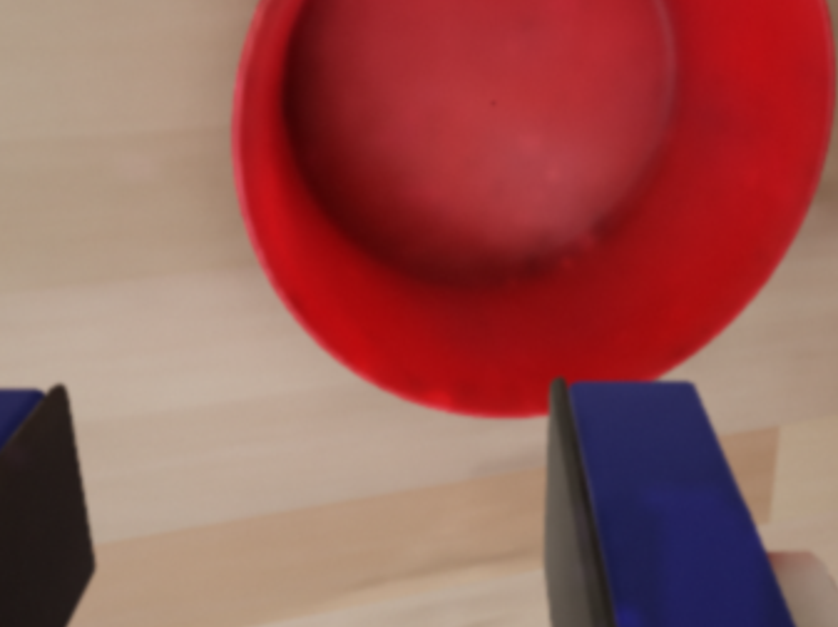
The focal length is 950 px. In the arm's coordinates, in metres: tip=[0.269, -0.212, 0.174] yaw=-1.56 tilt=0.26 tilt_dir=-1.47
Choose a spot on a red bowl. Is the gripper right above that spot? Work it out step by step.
Red bowl: at (451, 48)
Going straight down, the gripper lands at: (252, 169)
Error right in the image ≈ 0.046 m
Error up in the image ≈ 0.013 m
Image right, in the arm's axes = (cos(yaw), sin(yaw)) = (cos(-1.56), sin(-1.56)) = (0.011, -1.000)
Image up, in the arm's axes = (-sin(yaw), cos(yaw)) = (1.000, 0.011)
Move = error right * image right + error up * image up = 0.046 * (0.011, -1.000) + 0.013 * (1.000, 0.011) = (0.014, -0.046) m
Target = tip + move = (0.269, -0.212) + (0.014, -0.046) = (0.283, -0.258) m
Distance to move = sqrt(0.014^2 + (-0.046)^2) = 0.048 m
Lined up (within 0.02 m)? 0.048 >= 0.02, so no
